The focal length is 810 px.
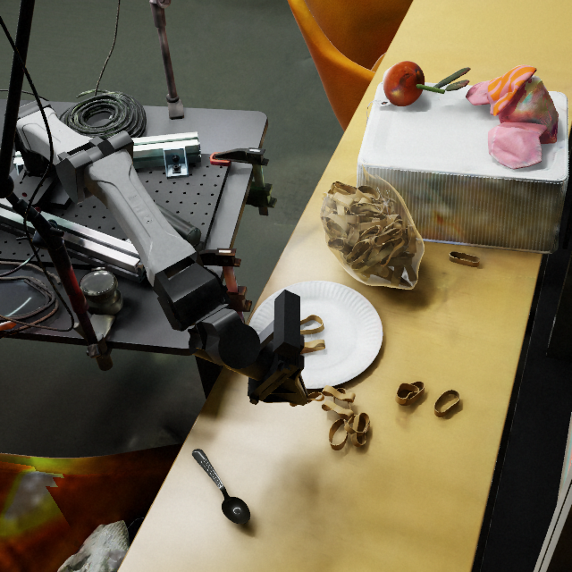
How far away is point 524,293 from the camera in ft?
4.62

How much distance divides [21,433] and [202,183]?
107.8cm

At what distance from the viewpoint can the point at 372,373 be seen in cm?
131.7

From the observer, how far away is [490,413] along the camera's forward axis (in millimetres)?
1248

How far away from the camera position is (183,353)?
3.989 ft

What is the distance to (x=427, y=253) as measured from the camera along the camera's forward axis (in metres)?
1.49

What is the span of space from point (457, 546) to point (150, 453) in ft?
1.77

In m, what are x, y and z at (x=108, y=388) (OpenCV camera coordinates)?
(-0.491, 0.283, 2.249)

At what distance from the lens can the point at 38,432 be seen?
2.17 meters

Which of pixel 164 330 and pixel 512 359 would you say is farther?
pixel 512 359

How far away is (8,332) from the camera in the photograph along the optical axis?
1.24 m

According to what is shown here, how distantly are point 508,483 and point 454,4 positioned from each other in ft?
3.96

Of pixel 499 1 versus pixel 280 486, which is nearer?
pixel 280 486

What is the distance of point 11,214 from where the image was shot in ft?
4.47

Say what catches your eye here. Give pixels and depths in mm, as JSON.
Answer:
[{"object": "crumpled cloth", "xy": [515, 90], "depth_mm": 1389}, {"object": "black spoon", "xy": [239, 512], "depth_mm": 1162}]

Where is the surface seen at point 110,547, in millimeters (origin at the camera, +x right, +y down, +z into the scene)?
(-292, 435, 1353)

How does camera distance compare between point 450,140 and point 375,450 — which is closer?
point 375,450

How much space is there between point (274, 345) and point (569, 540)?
20.41 inches
